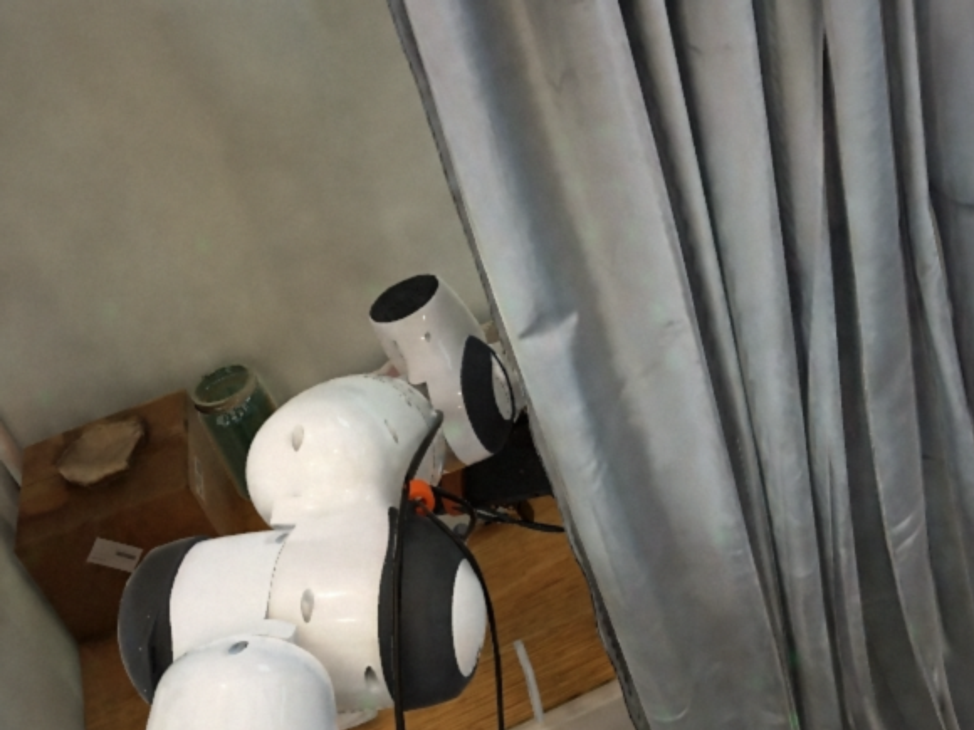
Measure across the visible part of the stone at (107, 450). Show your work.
True span ≈ 10.6 cm
Edges: (60, 473), (144, 434)
Apparent span = sqrt((144 - 60)^2 + (473 - 434)^2) = 93 px
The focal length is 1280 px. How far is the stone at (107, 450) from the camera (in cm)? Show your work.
Distance from the camera = focal length * true span / apparent span = 1280 * 10.6 / 93 = 145.9 cm
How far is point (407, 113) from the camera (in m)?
1.571
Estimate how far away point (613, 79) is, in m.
0.688
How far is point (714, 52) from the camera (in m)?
0.703
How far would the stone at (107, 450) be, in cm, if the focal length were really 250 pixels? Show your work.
Distance from the camera = focal length * true span / apparent span = 250 * 10.6 / 93 = 28.5 cm
